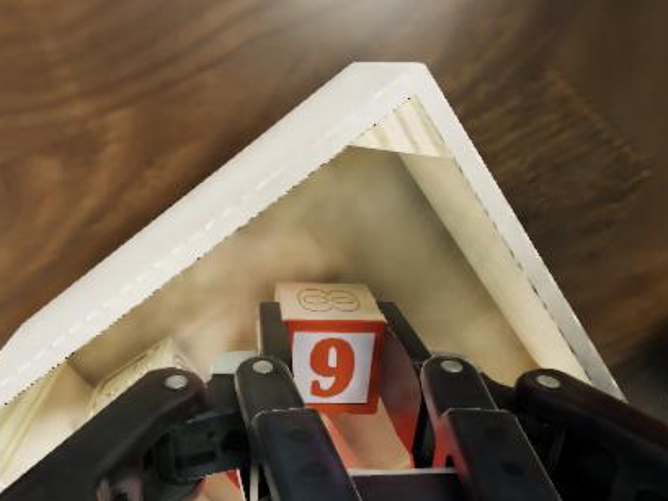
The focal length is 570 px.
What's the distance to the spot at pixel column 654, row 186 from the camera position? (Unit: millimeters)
About 192 mm
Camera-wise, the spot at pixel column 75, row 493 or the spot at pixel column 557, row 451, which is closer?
The spot at pixel column 75, row 493
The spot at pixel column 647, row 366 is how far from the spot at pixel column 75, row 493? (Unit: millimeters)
About 199 mm
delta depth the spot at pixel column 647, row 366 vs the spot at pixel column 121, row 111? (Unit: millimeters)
About 56 mm
